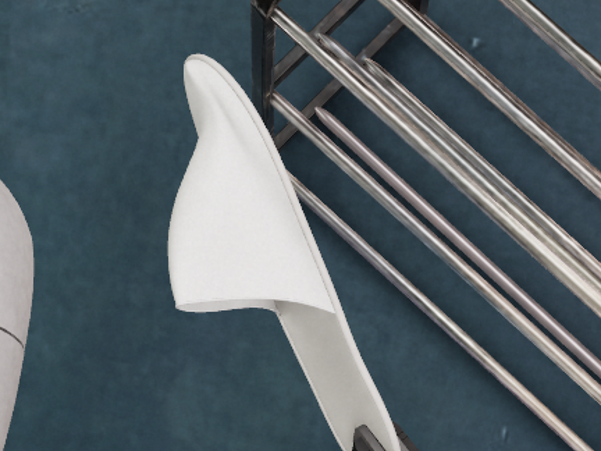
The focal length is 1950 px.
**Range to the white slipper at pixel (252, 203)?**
Roughly 3.6 feet

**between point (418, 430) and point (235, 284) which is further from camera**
Point (418, 430)

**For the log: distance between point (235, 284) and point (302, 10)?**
Roughly 1.8 feet

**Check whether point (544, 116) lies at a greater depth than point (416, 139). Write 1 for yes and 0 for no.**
1

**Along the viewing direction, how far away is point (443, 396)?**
Roughly 5.0 feet

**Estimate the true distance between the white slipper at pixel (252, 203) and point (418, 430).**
Roughly 1.5 feet

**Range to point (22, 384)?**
Roughly 5.0 feet

